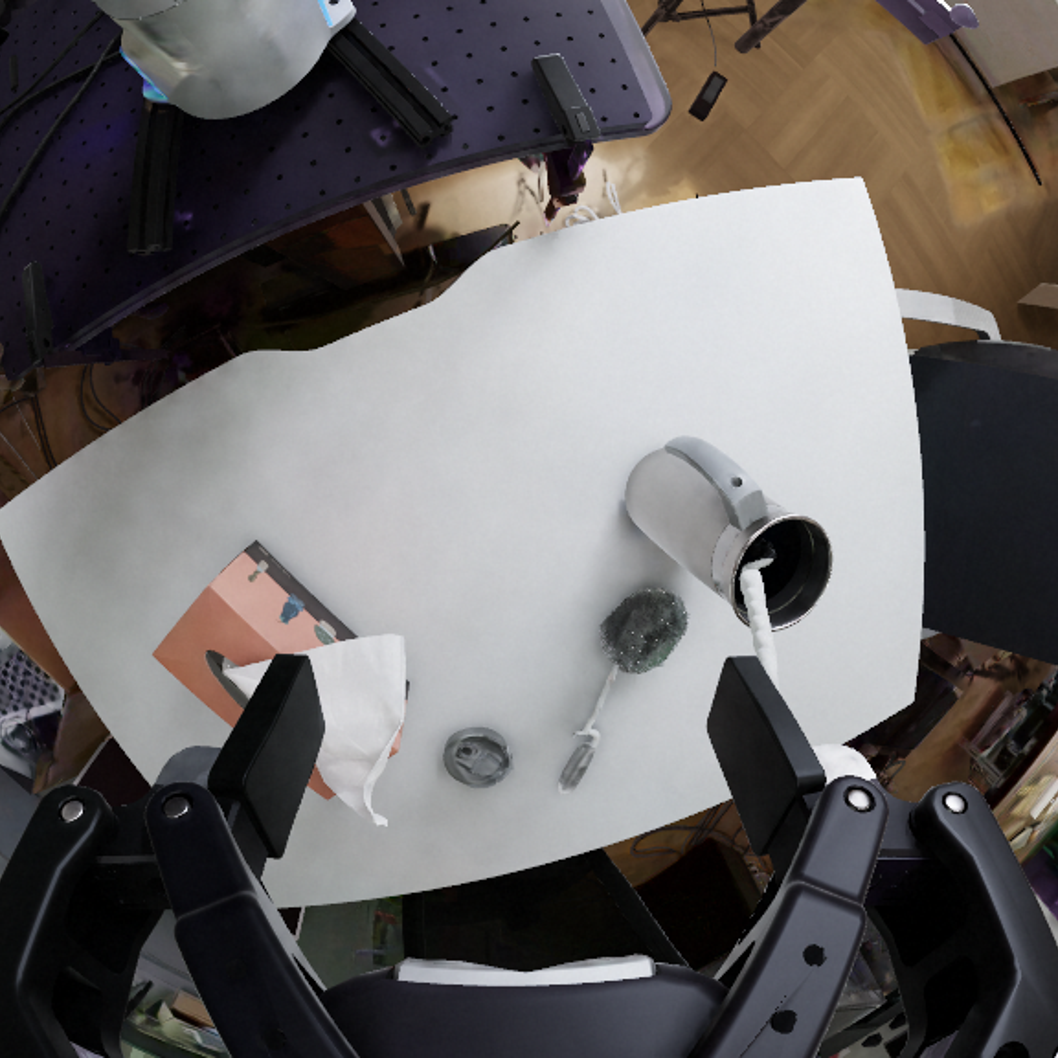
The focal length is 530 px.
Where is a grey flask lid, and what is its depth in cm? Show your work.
Position in the image: (474, 759)
Endpoints: (442, 757), (512, 757)
Size in pixels = 512 − 442 = 70 px
Real size ≈ 8.4 cm
Depth = focal length × real size / size in pixels = 530 × 8.4 / 70 = 63.6 cm
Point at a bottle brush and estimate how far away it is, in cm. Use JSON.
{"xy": [757, 546], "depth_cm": 34.4}
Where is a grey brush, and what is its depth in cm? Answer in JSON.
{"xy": [660, 629], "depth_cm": 52.8}
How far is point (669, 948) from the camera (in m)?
0.600
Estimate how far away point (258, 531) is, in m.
0.522
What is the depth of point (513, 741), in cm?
62.2
